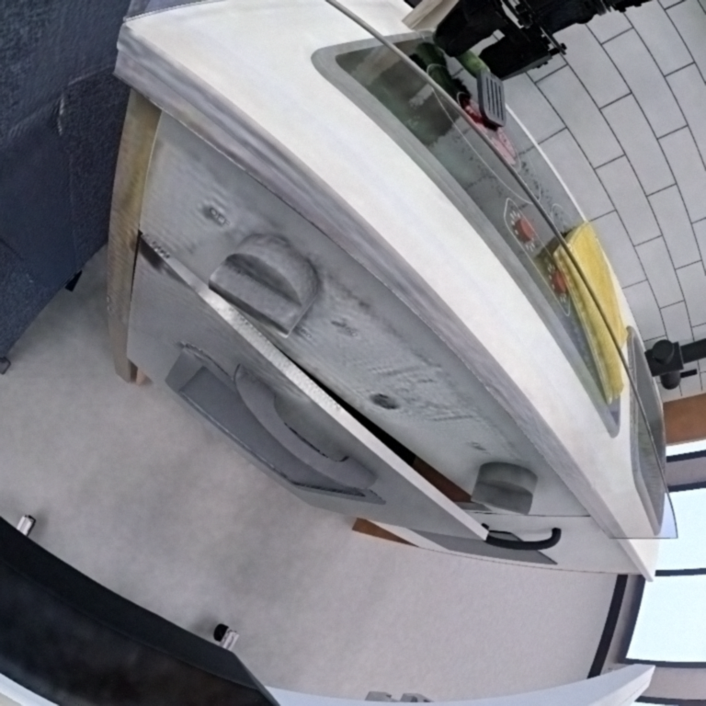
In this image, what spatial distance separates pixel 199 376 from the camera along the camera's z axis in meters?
0.29

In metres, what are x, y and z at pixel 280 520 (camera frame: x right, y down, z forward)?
(-0.159, 0.371, 0.724)

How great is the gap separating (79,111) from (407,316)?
40.6 cm

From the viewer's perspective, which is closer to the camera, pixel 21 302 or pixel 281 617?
pixel 21 302

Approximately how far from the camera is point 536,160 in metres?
0.22

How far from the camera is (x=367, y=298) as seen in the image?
0.449 ft

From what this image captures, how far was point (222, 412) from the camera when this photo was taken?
1.123ft

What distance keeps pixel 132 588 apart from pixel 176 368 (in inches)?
22.01

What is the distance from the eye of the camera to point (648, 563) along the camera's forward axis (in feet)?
0.85

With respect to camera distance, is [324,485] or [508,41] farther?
[324,485]

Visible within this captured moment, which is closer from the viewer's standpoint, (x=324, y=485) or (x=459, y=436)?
(x=459, y=436)

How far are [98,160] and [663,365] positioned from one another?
2.580ft

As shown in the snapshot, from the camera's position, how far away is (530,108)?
0.24 metres

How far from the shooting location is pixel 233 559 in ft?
2.10

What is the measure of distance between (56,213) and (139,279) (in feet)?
1.13

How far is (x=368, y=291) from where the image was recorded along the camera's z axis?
13.4 cm

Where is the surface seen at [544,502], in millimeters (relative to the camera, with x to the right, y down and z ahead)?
(140, 109, 221)
